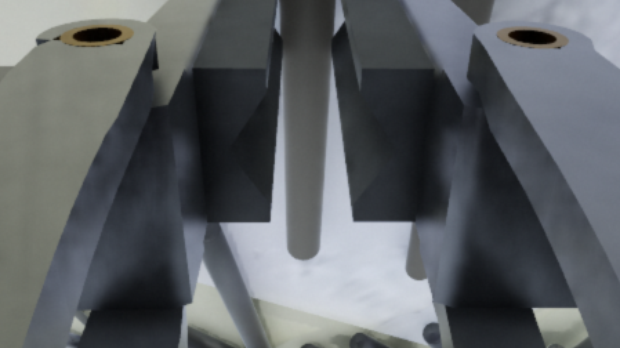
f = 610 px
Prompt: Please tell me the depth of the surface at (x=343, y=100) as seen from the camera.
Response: 3.8 inches.

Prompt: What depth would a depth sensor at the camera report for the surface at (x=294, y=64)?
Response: 4.9 inches.

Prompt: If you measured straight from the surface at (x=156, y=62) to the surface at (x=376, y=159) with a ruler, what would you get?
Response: 1.1 inches.

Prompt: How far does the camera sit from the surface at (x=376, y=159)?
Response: 2.8 inches.

